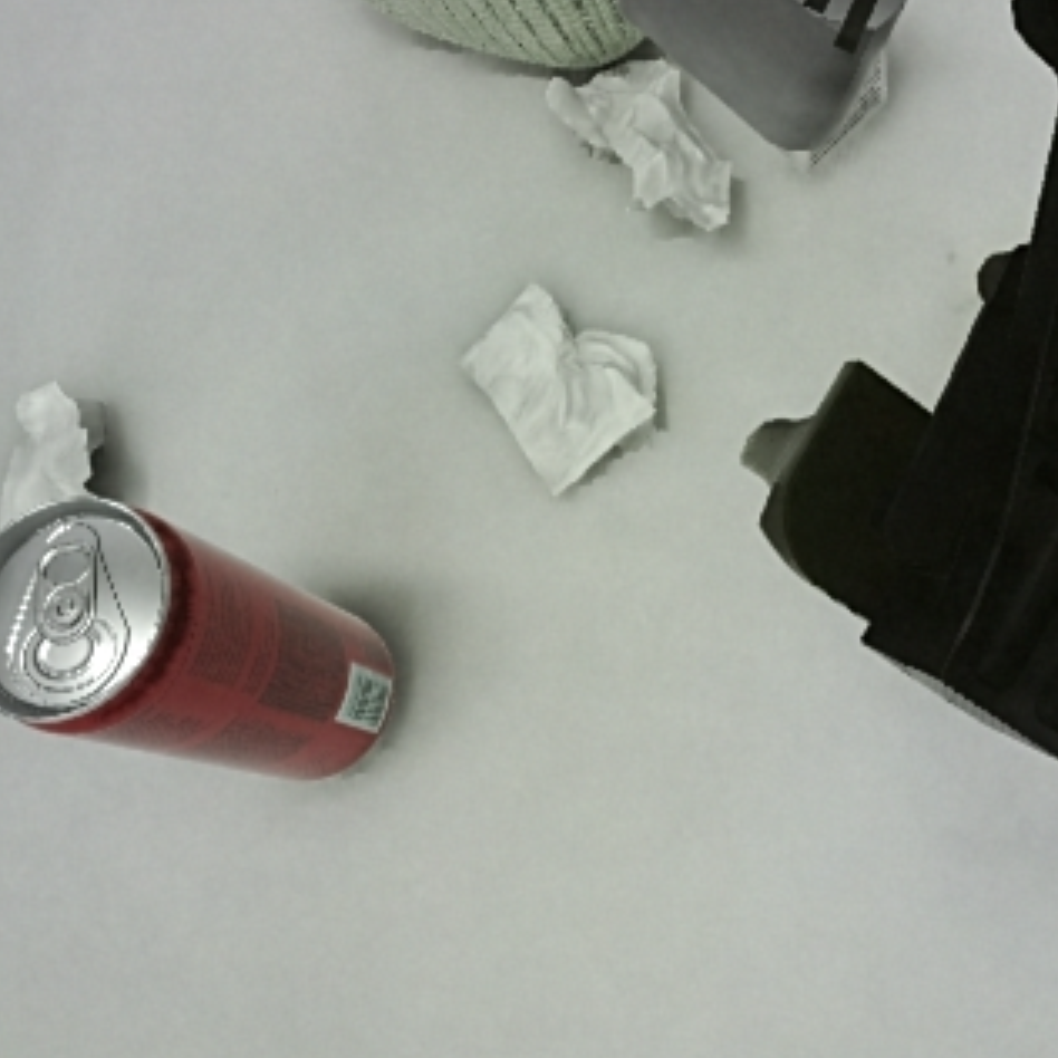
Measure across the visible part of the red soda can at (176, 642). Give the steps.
Physical size ≈ 5.8 cm
Endpoints: (154, 753), (198, 535)
Size in pixels = √((198 - 154)² + (753 - 535)²) = 222 px
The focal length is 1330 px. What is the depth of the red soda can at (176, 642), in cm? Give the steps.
Distance = focal length · physical size / size in pixels = 1330 · 5.8 / 222 = 34.7 cm
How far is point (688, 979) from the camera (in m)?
0.402
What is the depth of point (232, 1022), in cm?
41.6
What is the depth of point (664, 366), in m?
0.472
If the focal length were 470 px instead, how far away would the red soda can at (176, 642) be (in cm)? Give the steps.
Distance = focal length · physical size / size in pixels = 470 · 5.8 / 222 = 12.3 cm
